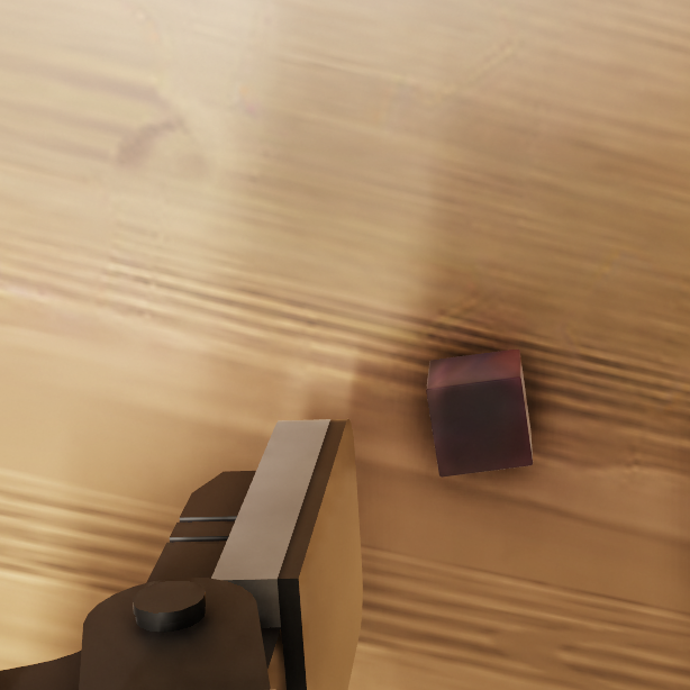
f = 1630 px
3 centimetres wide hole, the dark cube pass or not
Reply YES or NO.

YES

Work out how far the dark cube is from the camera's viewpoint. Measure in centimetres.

18.4 centimetres

